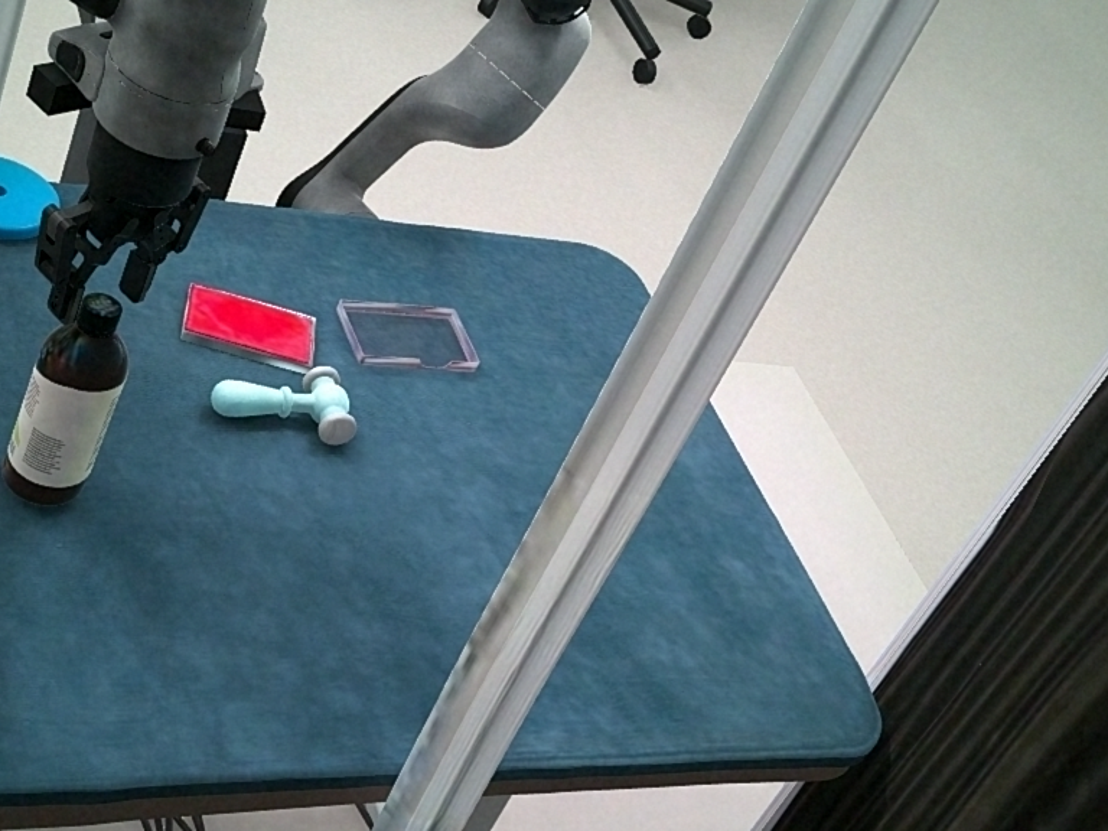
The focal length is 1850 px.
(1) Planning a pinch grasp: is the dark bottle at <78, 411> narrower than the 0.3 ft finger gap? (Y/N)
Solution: Y.
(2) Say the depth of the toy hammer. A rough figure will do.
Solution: Close to 5 ft.
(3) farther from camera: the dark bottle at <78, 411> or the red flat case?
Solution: It would be the red flat case.
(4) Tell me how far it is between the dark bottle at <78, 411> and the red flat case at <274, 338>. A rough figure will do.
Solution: Roughly 1 ft.
